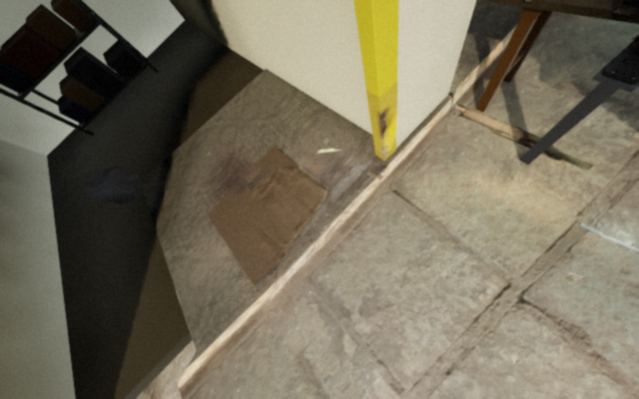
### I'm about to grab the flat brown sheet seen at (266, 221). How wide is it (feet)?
The real width of the flat brown sheet seen at (266, 221) is about 2.1 feet.

